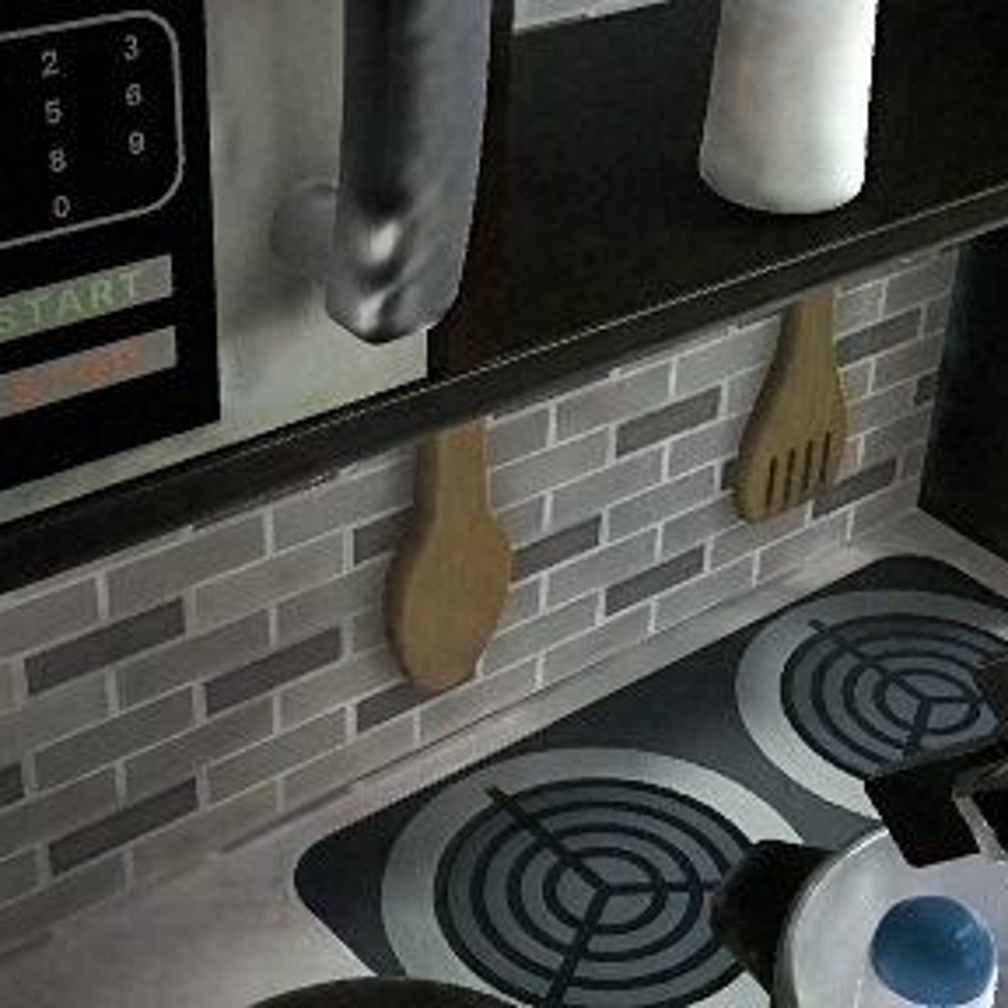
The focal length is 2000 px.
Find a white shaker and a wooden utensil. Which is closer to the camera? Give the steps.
White shaker: at (757, 106), depth ~ 39.2 cm
Wooden utensil: at (446, 565), depth ~ 53.1 cm
Compare the depths: 39.2 < 53.1
Answer: white shaker
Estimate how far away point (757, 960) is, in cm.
44.8
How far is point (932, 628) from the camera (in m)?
0.645
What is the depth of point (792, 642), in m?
0.632
